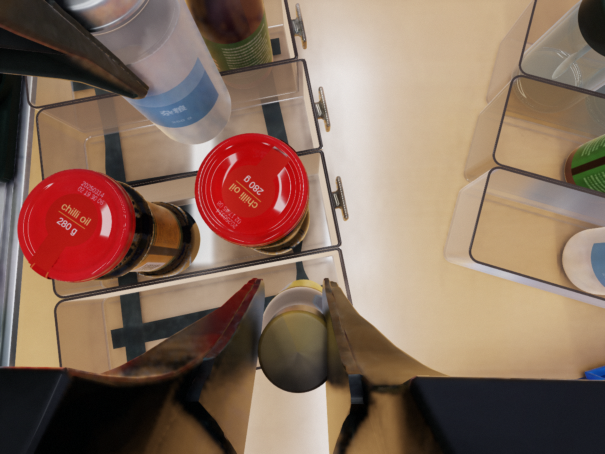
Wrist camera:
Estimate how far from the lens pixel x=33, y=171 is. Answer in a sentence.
By my estimate, pixel x=33, y=171 is 35.6 cm from the camera.

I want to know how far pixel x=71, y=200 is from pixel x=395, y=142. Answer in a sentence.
Between pixel x=71, y=200 and pixel x=395, y=142, the distance is 27.4 cm.

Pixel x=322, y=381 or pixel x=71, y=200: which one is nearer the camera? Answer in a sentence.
In this photo, of pixel x=322, y=381 and pixel x=71, y=200, the one closer to the camera is pixel x=322, y=381.

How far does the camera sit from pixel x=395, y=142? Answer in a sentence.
Relative to the camera, pixel x=395, y=142 sits at a depth of 35.1 cm.

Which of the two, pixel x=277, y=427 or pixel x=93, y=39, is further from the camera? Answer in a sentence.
Of pixel x=277, y=427 and pixel x=93, y=39, the one farther from the camera is pixel x=277, y=427.

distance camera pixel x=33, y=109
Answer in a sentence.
From the lens, pixel x=33, y=109 is about 37.1 cm away.

